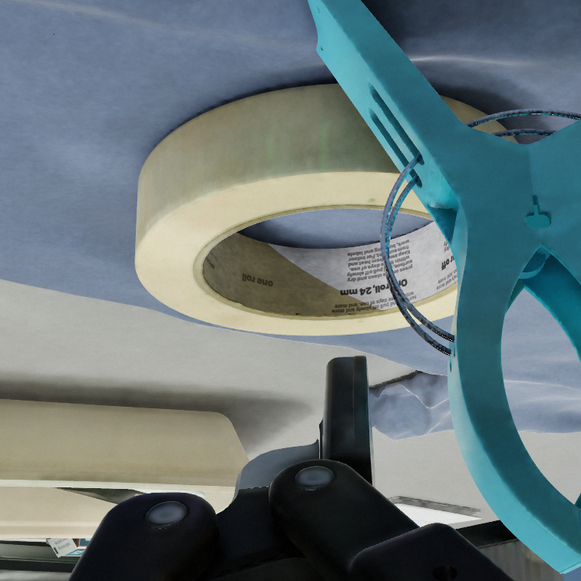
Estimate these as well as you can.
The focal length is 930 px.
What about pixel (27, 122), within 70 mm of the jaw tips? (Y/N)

N.

